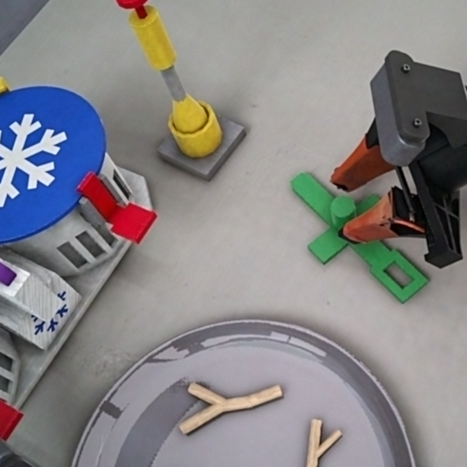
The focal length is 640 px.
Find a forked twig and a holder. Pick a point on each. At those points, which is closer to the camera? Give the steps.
Forked twig: pixel (222, 405), depth: about 49.6 cm
Holder: pixel (219, 131), depth: about 60.8 cm
Compare the depths: 49.6 < 60.8
Closer to the camera: forked twig
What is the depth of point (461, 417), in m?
0.47
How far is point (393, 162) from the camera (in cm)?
40.3
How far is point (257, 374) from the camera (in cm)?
51.2
